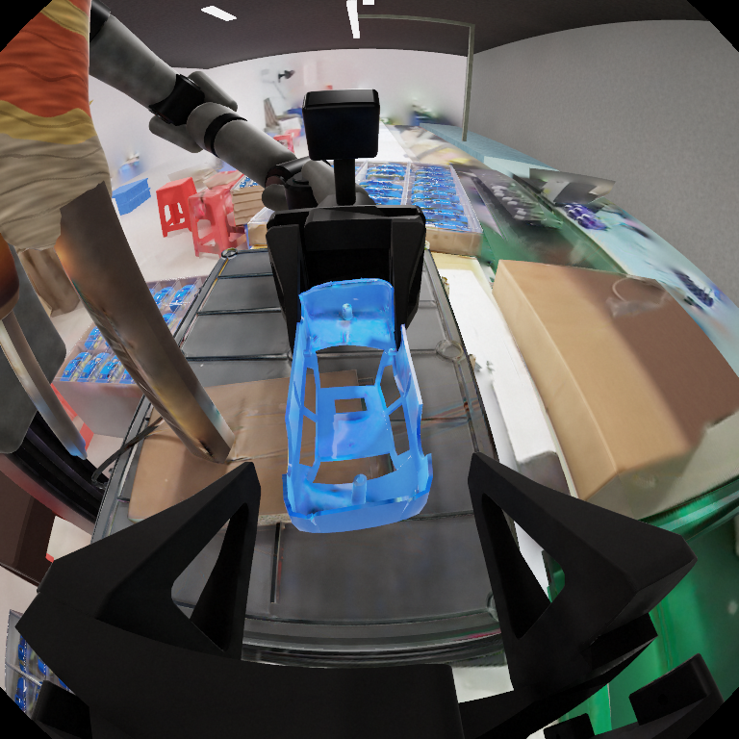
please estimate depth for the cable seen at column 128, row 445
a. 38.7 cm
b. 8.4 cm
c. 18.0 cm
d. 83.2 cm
c

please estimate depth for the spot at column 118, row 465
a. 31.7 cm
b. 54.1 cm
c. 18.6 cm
c

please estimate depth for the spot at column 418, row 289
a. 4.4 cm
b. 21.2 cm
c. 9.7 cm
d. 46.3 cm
b

